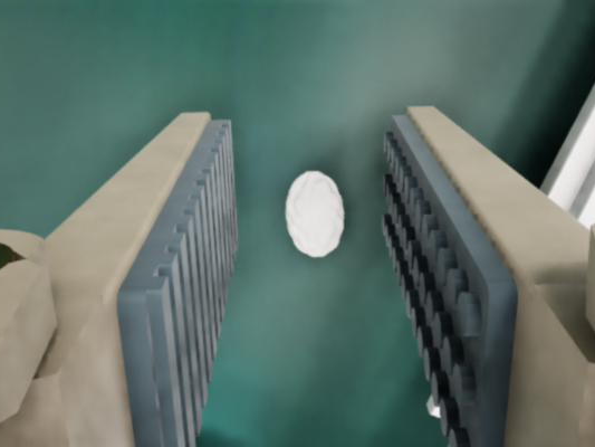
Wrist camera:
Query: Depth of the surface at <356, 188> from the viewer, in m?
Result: The surface at <356, 188> sits about 0.113 m away.
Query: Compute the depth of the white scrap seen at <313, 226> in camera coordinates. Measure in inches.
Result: I'd estimate 4.4 in.
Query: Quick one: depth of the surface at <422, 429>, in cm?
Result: It's about 12.6 cm away.
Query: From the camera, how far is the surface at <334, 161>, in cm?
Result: It's about 11.2 cm away.
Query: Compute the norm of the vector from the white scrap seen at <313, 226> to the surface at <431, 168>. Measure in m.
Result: approx 0.040 m
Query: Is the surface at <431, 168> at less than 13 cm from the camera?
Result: yes
